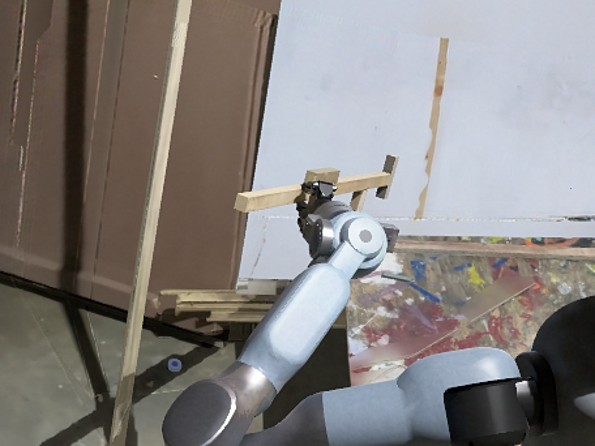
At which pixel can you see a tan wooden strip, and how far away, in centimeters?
[389,167], 209.8 centimeters

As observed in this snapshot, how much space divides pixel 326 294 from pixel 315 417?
0.190 metres

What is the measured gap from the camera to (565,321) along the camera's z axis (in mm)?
1239

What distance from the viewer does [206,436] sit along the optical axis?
1.214m

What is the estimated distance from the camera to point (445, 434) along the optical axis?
1.197 meters

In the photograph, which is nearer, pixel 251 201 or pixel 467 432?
pixel 467 432

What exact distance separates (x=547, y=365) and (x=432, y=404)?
14.9cm

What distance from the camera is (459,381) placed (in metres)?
1.201

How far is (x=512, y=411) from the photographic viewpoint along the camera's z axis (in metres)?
1.200

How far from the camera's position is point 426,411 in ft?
3.941

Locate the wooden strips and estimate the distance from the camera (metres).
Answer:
(247, 309), 2.423 metres

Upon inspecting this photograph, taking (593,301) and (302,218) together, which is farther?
(302,218)

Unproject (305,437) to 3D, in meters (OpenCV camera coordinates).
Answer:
(0.010, 0.260, 1.224)

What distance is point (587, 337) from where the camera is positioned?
3.986ft

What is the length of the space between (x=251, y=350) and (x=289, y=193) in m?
0.397

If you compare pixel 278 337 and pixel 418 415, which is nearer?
pixel 418 415

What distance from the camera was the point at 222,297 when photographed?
95.24 inches

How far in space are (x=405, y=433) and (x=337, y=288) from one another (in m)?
0.233

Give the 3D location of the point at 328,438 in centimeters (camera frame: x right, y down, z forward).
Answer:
(3.7, 26.1, 122.0)
